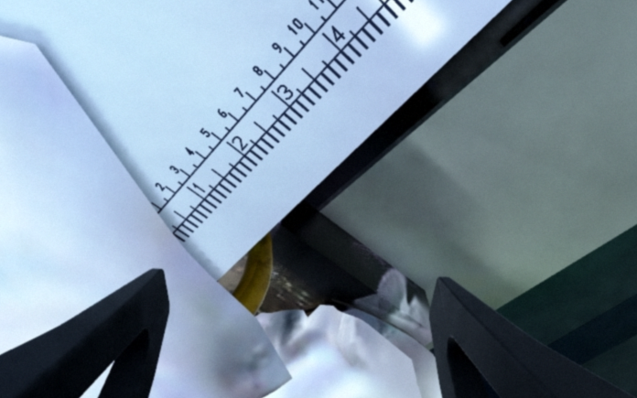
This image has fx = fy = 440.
[INFO] depth gap the spot at pixel (618, 103) vs the spot at pixel (350, 134): 11.6 in.
[INFO] depth gap the spot at pixel (42, 209) vs the spot at pixel (426, 65): 0.9 in.
[INFO] depth gap the spot at pixel (134, 83) vs the spot at pixel (456, 348): 1.7 in.
[INFO] camera depth of the spot at pixel (184, 172): 6.4 in.
